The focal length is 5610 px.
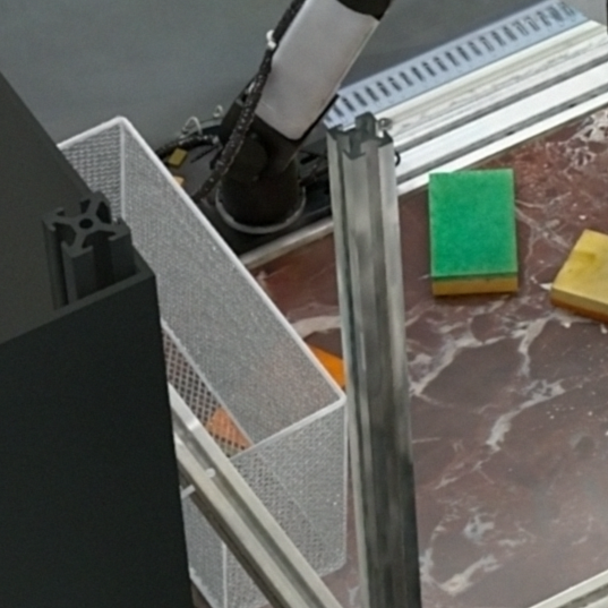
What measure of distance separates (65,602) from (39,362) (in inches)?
8.44

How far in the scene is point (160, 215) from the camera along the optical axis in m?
4.11

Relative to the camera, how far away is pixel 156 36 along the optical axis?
15.351ft

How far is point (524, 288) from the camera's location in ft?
14.64

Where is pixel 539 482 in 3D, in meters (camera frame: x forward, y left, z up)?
(4.323, -0.181, -0.138)

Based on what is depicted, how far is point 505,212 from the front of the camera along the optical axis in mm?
4490

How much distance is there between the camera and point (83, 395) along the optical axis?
10.811 feet

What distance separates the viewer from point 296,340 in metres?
3.94

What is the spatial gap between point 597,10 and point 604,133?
19.32 inches

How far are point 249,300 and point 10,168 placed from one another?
0.60 m

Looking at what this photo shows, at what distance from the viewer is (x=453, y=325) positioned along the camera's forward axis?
4.44 metres

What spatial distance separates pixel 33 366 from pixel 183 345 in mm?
915

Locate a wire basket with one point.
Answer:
(160,241)

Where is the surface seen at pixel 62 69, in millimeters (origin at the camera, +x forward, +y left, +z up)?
(4659, 200, 194)

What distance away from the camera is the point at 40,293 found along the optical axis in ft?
11.42

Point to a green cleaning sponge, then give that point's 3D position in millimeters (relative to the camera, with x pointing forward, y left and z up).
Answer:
(454, 200), at (4502, -121, 83)
